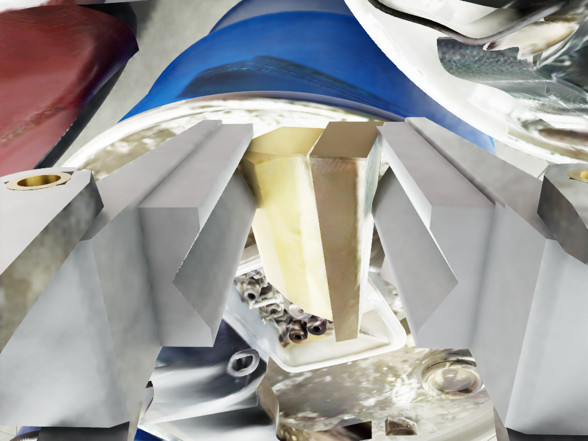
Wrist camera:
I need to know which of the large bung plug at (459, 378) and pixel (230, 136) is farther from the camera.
the large bung plug at (459, 378)
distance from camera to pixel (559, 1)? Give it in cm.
21.1 centimetres
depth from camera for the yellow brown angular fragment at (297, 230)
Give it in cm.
10.8 centimetres
